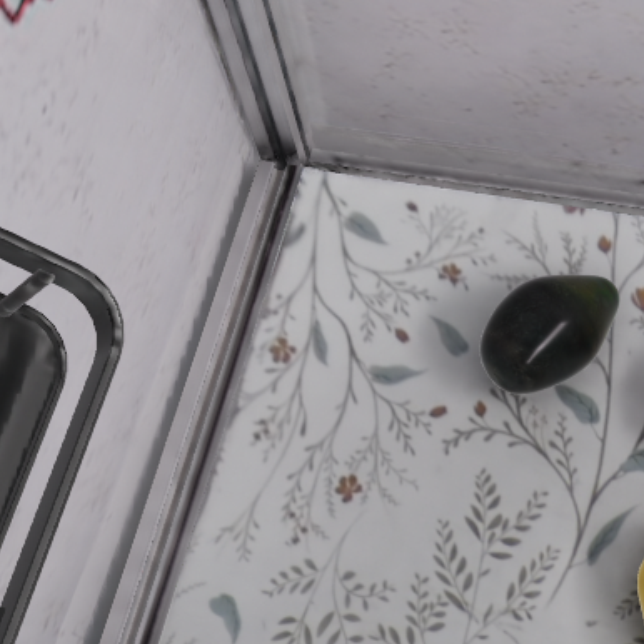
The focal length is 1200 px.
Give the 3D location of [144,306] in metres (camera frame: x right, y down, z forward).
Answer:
(-0.100, -0.009, 0.679)

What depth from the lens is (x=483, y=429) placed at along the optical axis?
668 millimetres

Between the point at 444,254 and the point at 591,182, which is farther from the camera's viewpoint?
the point at 591,182

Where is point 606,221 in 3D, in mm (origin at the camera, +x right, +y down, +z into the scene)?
(171, -61, 714)

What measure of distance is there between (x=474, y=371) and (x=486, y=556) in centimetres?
10.6

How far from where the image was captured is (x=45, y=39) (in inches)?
20.55

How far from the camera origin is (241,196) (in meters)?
0.801

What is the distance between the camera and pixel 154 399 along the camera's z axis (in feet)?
2.337

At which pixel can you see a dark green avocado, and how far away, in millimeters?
(534,342), 628 millimeters

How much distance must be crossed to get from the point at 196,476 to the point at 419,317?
0.158 meters

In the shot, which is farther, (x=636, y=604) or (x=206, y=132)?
(x=206, y=132)

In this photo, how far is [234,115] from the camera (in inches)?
30.18

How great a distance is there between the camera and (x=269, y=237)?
2.491 feet

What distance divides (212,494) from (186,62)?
24.4 cm

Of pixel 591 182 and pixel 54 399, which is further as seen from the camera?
pixel 591 182

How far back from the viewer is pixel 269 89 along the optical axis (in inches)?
29.01

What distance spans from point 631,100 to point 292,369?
26.2cm

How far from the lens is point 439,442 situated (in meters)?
0.669
